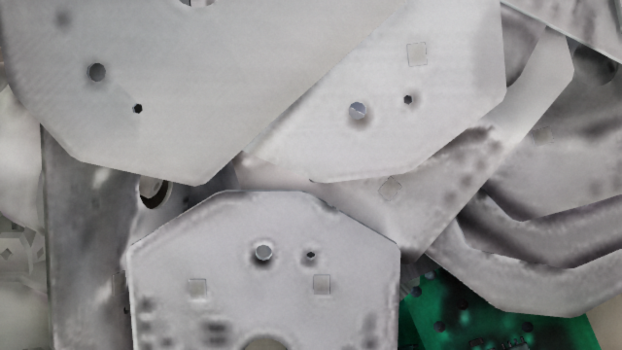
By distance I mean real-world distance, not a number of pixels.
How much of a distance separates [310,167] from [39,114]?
4.0cm

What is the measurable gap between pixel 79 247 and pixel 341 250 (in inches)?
1.67

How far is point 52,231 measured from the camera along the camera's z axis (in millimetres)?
102

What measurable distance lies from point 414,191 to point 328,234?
1.7cm

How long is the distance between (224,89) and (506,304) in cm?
6.4

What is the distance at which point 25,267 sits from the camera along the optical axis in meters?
0.120

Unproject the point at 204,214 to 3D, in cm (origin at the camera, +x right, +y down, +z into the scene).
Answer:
(-1.7, 0.6, 10.8)

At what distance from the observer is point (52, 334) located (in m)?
0.103

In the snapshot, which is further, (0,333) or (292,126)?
(0,333)

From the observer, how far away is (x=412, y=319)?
135 mm

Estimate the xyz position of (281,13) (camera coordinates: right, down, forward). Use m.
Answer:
(-0.004, -0.023, 0.096)

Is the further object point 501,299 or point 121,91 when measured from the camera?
point 501,299

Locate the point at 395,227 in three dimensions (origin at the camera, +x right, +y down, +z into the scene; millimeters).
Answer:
(14, 9, 114)

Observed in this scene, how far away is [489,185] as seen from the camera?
0.117 m

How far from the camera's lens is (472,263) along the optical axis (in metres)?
0.120

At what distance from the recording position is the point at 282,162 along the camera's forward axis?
10.1 centimetres

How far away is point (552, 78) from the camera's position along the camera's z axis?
112mm

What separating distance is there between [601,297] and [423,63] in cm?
5.6

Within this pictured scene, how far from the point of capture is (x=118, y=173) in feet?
0.370

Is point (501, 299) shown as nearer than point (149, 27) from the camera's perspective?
No

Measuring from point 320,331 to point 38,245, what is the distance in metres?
0.056
